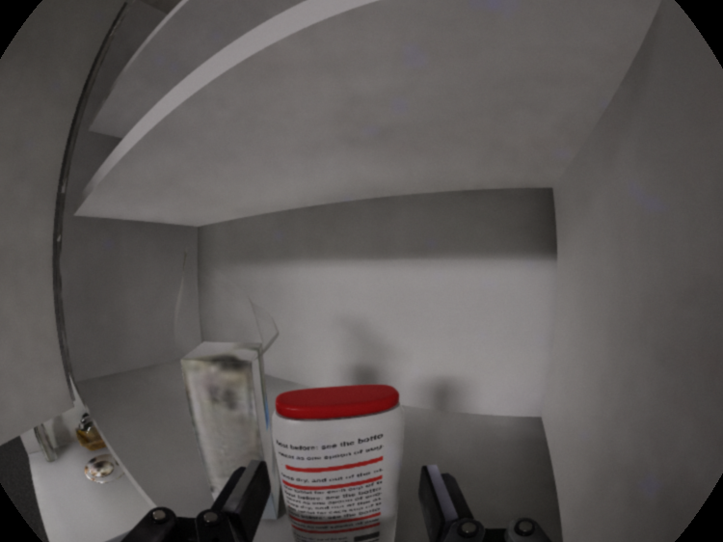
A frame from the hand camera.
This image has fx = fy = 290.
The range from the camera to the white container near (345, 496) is 8.6 centimetres.
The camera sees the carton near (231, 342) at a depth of 12.9 centimetres.
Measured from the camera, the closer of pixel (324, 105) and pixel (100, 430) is pixel (324, 105).
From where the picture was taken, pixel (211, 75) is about 9.2 centimetres away.
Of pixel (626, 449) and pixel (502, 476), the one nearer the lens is pixel (626, 449).
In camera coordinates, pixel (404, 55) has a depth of 8.6 centimetres.
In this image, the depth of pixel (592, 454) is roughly 9.8 centimetres.
